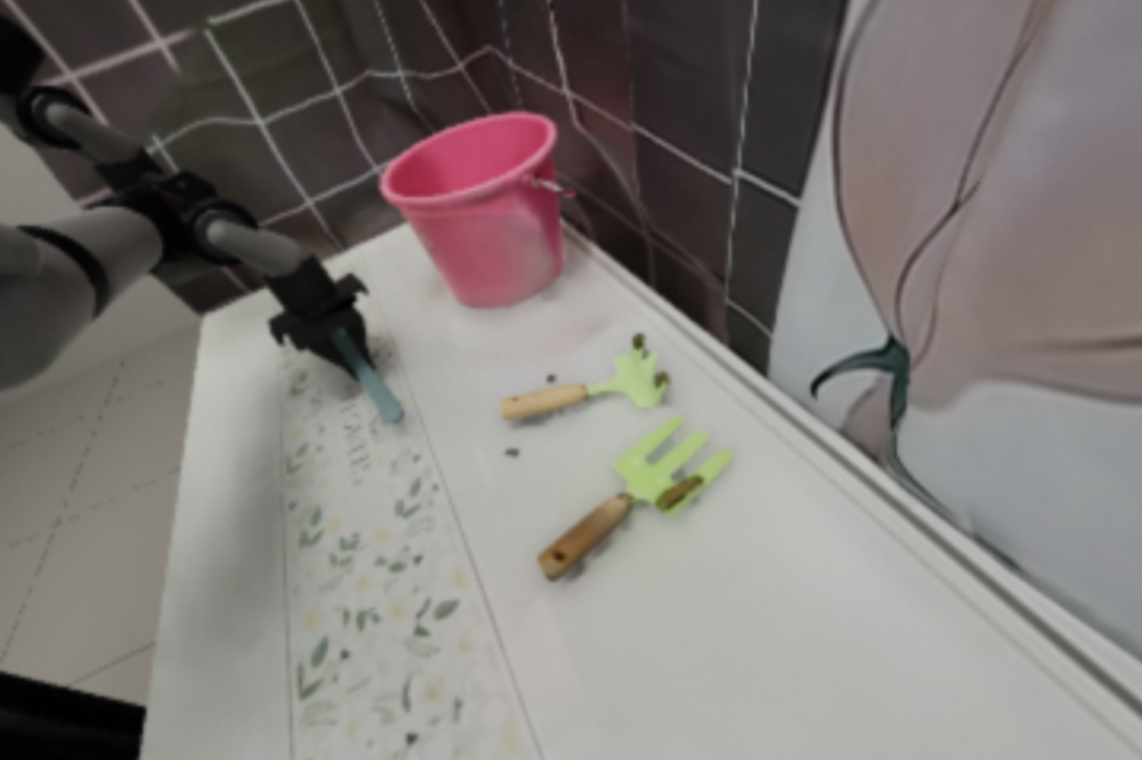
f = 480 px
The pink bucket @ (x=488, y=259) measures 16.7 cm across.
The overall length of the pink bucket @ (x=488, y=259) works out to 24.3 cm.
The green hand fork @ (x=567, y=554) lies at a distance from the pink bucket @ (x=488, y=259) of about 32.6 cm.
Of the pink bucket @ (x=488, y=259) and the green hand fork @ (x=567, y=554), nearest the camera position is the green hand fork.
